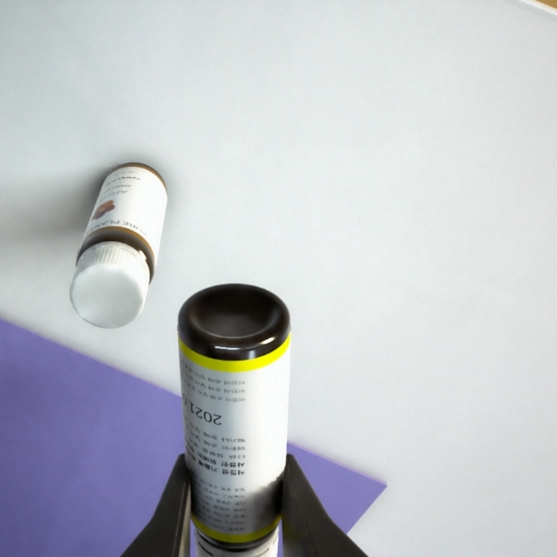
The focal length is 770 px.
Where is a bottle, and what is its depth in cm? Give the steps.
Location: (250, 421)
Endpoints: (183, 415), (287, 415)
Apparent size = 287 − 183 = 104 px
Real size ≈ 2.3 cm
Depth = focal length × real size ÷ apparent size = 770 × 2.3 ÷ 104 = 17.0 cm
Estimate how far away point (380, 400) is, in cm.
32.7
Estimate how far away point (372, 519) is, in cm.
36.1
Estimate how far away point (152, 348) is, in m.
0.318
